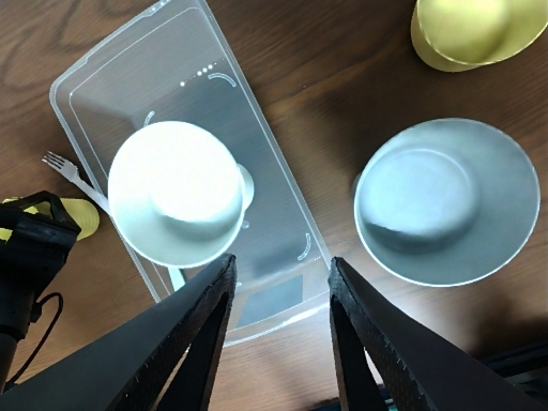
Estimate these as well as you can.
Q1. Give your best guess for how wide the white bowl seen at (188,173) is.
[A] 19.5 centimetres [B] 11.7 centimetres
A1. [B] 11.7 centimetres

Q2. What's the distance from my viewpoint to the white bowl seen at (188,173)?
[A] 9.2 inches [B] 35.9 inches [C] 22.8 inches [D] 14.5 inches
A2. [A] 9.2 inches

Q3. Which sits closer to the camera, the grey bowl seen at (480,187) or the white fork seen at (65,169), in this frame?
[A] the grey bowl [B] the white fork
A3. [A] the grey bowl

